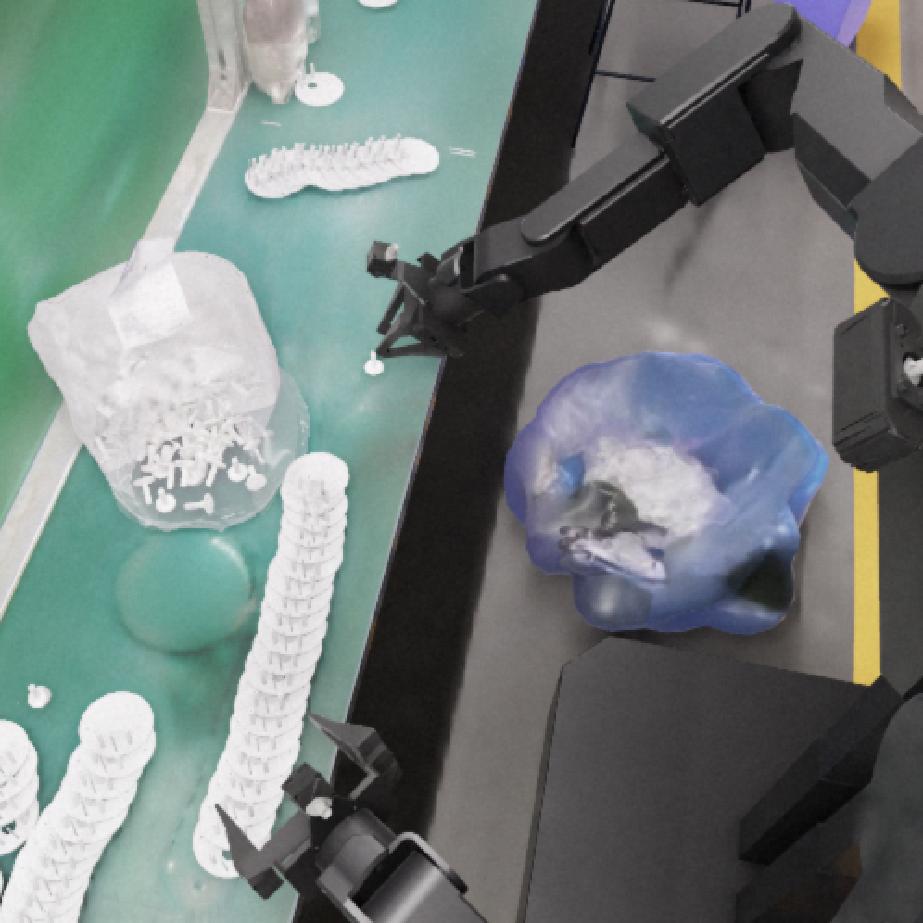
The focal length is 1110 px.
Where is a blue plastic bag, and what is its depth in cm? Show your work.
Pixel: (690, 527)
Opposite edges: (504, 489), (815, 493)
Size in the image = √((815 - 504)² + (493 - 489)²) = 311 px
Actual size ≈ 52.9 cm
Distance = focal length × actual size / size in the image = 1110 × 52.9 / 311 = 188.8 cm
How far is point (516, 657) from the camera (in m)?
1.854
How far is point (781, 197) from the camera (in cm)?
245.2
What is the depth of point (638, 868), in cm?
144.2
